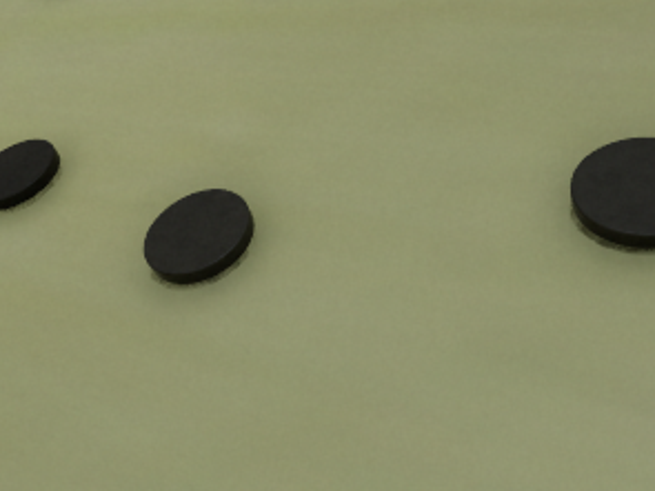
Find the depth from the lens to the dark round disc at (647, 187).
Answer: Approx. 0.098 metres
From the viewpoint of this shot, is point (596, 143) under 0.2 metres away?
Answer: Yes
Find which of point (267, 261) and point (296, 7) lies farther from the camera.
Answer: Point (296, 7)
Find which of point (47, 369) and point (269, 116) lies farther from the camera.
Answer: Point (269, 116)
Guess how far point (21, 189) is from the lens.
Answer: Approx. 0.143 metres
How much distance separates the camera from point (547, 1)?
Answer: Approx. 0.140 metres
